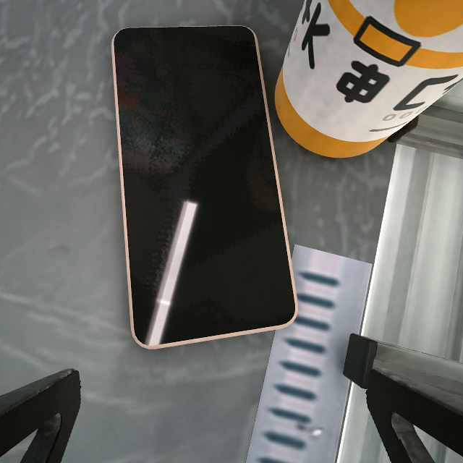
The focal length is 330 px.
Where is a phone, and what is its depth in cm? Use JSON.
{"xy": [194, 227], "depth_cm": 15.8}
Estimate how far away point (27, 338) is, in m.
0.160
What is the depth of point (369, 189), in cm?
17.0
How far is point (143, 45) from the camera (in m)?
0.172
